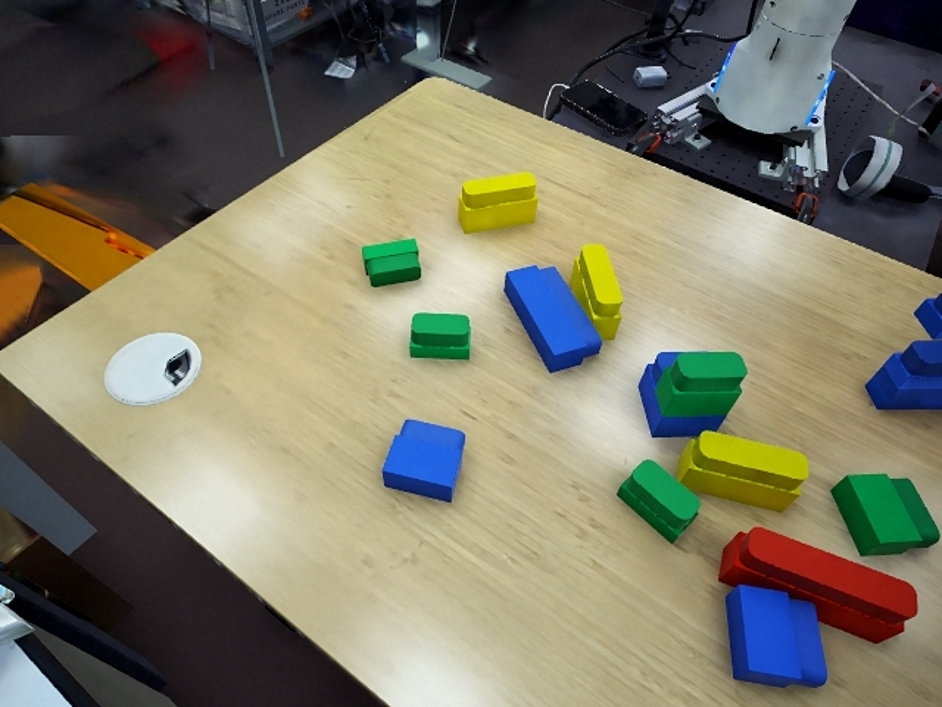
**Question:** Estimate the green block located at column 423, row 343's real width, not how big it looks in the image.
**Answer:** approx. 62 millimetres

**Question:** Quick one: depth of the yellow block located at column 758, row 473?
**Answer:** approx. 530 millimetres

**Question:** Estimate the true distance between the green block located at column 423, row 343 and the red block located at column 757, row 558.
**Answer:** approx. 360 millimetres

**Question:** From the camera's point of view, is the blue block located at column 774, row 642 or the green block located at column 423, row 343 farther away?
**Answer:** the green block

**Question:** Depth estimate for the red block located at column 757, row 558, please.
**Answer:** approx. 478 millimetres

